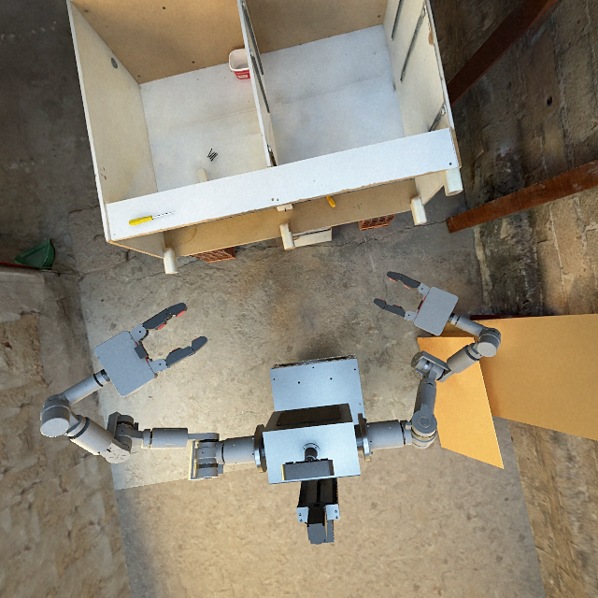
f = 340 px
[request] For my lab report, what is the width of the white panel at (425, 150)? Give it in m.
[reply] 0.14 m
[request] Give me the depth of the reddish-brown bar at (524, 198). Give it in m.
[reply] 1.73 m
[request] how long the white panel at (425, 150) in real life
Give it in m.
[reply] 1.24 m
